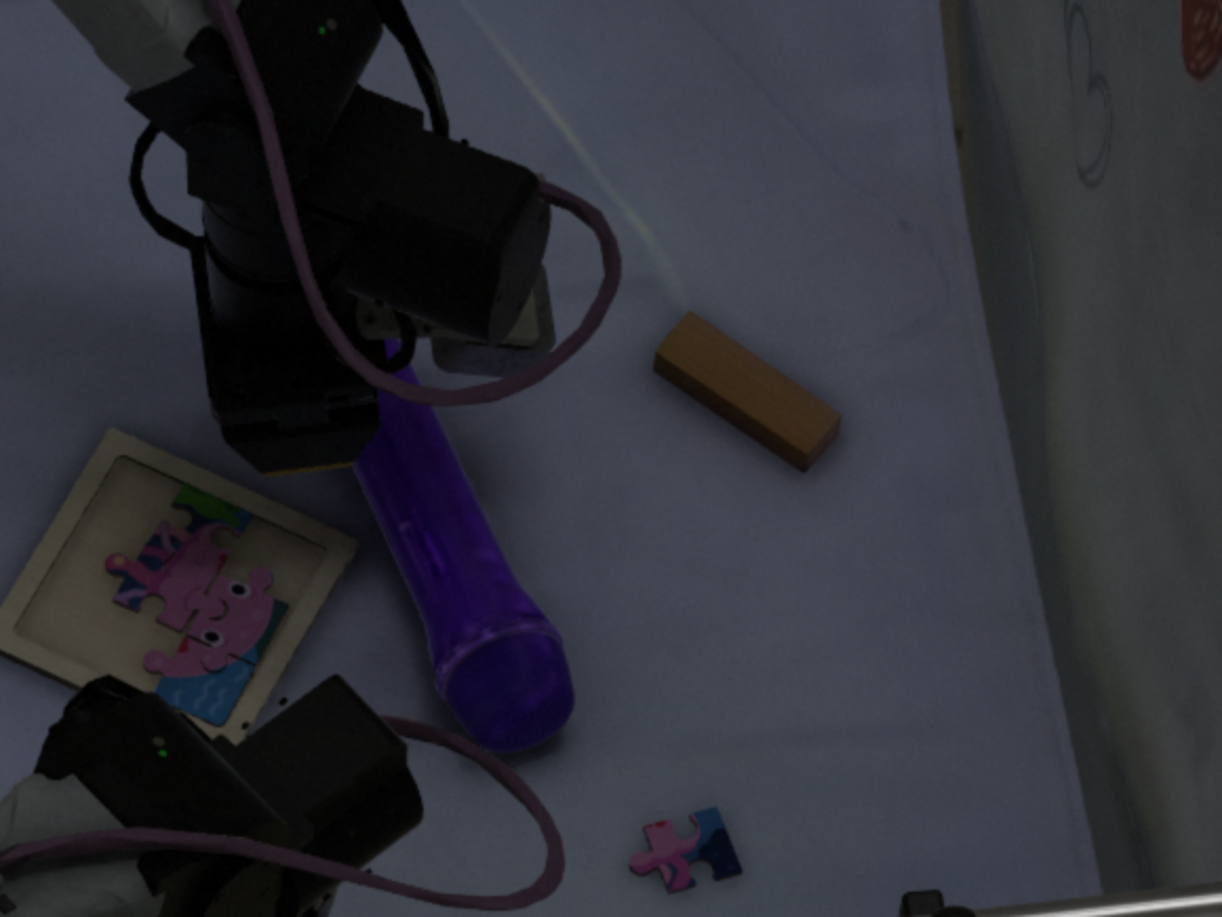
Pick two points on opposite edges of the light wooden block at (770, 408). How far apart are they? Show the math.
True size ~ 7.7 cm
Edge pixels: (666, 337), (827, 447)
Apparent size = sqrt((827 - 666)**2 + (447 - 337)**2) = 195 px
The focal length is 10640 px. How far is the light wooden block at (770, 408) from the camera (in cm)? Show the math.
Depth = focal length * true size / apparent size = 10640 * 7.7 / 195 = 420.1 cm
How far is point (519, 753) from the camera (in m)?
4.077
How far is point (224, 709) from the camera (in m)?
4.079
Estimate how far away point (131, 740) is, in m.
3.614
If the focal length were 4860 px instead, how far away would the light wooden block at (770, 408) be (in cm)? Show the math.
Depth = focal length * true size / apparent size = 4860 * 7.7 / 195 = 191.9 cm
